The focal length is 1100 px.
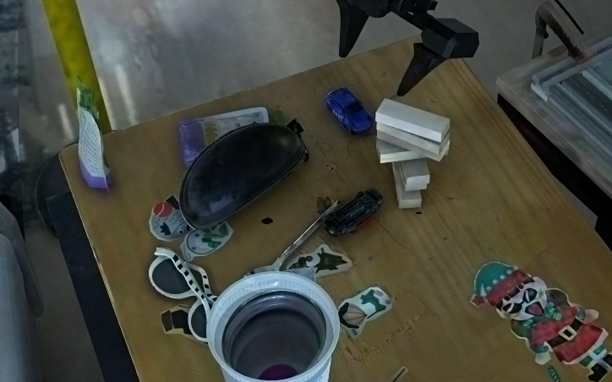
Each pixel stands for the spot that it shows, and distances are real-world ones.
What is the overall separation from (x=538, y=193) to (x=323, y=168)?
0.242 m

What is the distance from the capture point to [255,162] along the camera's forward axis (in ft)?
3.957

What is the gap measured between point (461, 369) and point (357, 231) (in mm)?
199

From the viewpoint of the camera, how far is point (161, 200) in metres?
1.245

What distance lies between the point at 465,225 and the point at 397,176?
93 mm

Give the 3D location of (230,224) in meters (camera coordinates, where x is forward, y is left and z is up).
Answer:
(1.220, 0.084, -0.037)

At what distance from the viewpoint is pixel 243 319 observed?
1011 millimetres

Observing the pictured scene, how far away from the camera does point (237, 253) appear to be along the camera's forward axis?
1194 millimetres

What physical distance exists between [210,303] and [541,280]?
0.345m

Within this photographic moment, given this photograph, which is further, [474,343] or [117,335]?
[117,335]

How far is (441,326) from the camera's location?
44.34 inches

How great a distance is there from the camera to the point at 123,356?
173.9cm

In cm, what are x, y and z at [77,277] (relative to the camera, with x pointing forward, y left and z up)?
(184.0, 38.4, -14.6)

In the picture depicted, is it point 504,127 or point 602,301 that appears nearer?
point 602,301

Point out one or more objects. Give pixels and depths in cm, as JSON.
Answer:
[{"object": "food pouch", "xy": [91, 152], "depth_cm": 121.2}, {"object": "black toy car", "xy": [333, 222], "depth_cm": 119.6}, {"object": "black glasses case", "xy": [249, 166], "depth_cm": 120.3}]

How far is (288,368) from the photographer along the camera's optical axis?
3.422ft

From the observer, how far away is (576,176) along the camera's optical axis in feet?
5.472

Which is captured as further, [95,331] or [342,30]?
[95,331]
